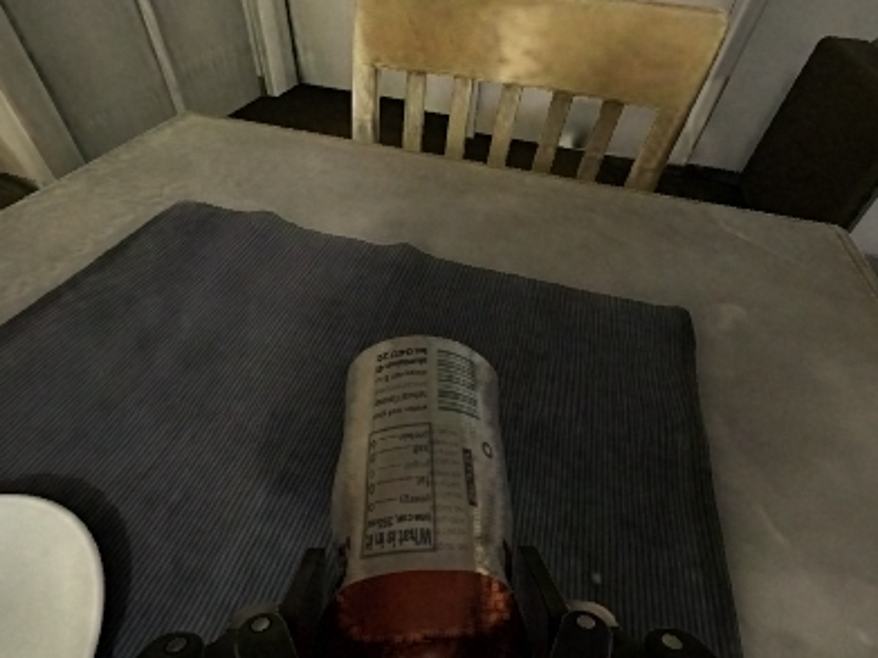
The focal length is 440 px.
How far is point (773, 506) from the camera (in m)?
0.228
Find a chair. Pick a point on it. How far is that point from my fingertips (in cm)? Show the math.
Where the fingertips would meet: pixel (422, 564), depth ≈ 16.0 cm
Chair: pixel (492, 19), depth ≈ 51.4 cm
Forward = object depth − fingertip depth = 51.4 − 16.0 = 35.4 cm
Right of the fingertips ≈ 8.6 cm
Down from the fingertips ≈ -42.5 cm
Total distance = √(forward² + right² + down²) = √(35.4² + 8.6² + (-42.5)²) = 56.0 cm
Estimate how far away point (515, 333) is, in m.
0.304
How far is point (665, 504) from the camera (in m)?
0.224
